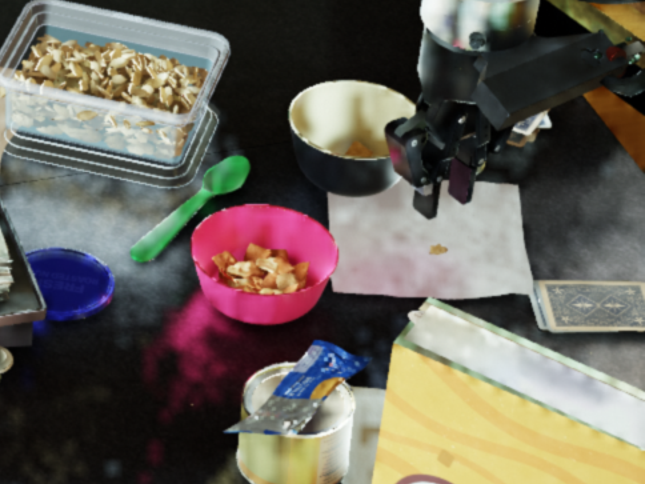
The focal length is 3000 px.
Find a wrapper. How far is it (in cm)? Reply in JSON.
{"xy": [315, 387], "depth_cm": 221.5}
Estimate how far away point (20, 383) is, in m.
2.308
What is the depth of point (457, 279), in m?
2.447
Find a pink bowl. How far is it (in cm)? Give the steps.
Position in the image: (245, 242)
Opposite edges: (194, 264), (337, 264)
Size in pixels = 337 - 194 = 143 px
True size ~ 11.8 cm
Distance from the camera = focal length * true size / size in pixels = 3000 * 11.8 / 143 = 247.6 cm
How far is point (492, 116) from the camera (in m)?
2.260
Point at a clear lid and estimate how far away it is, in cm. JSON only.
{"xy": [71, 156], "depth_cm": 253.2}
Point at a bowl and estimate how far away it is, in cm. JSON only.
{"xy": [336, 120], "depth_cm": 256.5}
